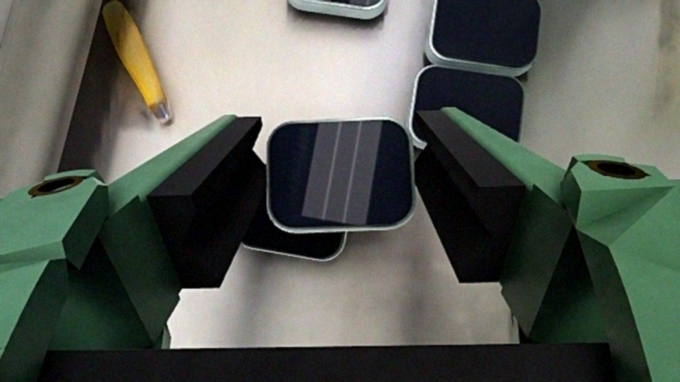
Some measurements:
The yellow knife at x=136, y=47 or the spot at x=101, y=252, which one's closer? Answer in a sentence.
Pretty sure it's the spot at x=101, y=252.
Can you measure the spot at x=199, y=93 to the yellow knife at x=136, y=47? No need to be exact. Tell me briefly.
About 4 cm, straight-line.
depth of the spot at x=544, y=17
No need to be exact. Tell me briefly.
15 cm.
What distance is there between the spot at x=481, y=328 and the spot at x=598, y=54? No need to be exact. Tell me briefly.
Close to 14 cm.
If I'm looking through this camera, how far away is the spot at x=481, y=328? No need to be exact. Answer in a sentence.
It's roughly 13 cm from the lens.
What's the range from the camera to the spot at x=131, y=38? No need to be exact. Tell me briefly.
Roughly 14 cm from the viewpoint.
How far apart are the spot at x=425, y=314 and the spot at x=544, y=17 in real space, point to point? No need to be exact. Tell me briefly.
Around 15 cm, point to point.
